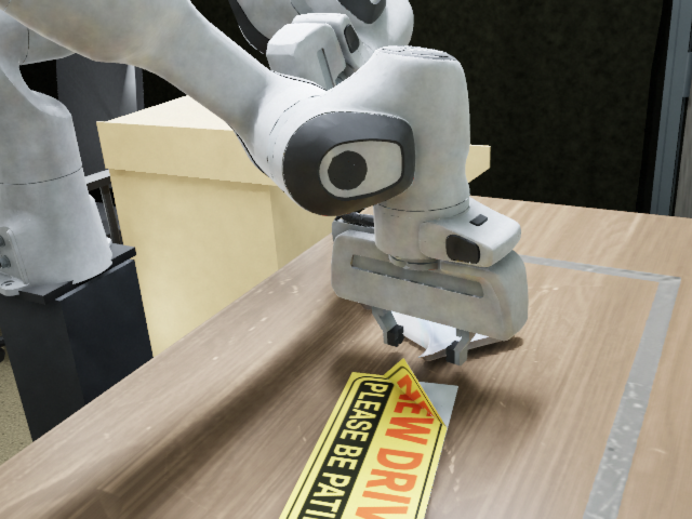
Estimate the camera's range to the bumper sticker seen at (369,448). Use m. Return JSON.
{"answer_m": 0.62}
If I'm looking through this camera, how far away is point (239,173) (m)? Return JSON.
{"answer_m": 1.70}
Work out how far point (627,140) is from the camera's viewpoint. Use m. Return JSON.
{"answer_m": 2.17}
Is point (409,481) out past 0.75 m from the camera? Return JSON.
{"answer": false}
Estimate how far point (239,173) lies from point (178,156) in the physical scene. Use m. Return JSON.
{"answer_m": 0.18}
How far is point (54,291) from me, looking through this camera (m)? Return JSON.
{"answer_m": 0.94}
Tell me the distance between the camera and point (178,156). Use m. Return JSON.
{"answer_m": 1.77}
For this image, determine the depth of point (188,322). Use m. Return JSON.
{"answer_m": 1.99}
